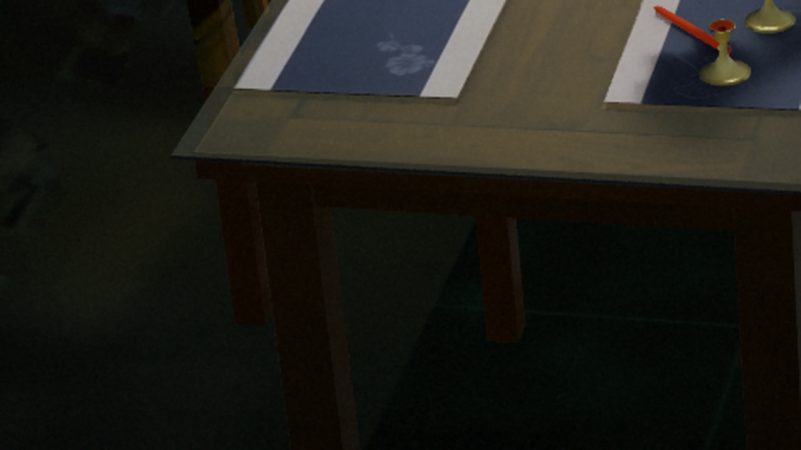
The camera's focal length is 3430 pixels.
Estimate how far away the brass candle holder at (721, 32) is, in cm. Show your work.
True size ≈ 8.3 cm
Edge pixels: (724, 20), (724, 84)
Size in the image = 84 - 20 = 64 px
Distance = focal length × true size / size in the image = 3430 × 8.3 / 64 = 444.8 cm
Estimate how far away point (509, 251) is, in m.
5.187
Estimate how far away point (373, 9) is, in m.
4.652
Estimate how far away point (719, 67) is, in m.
4.398
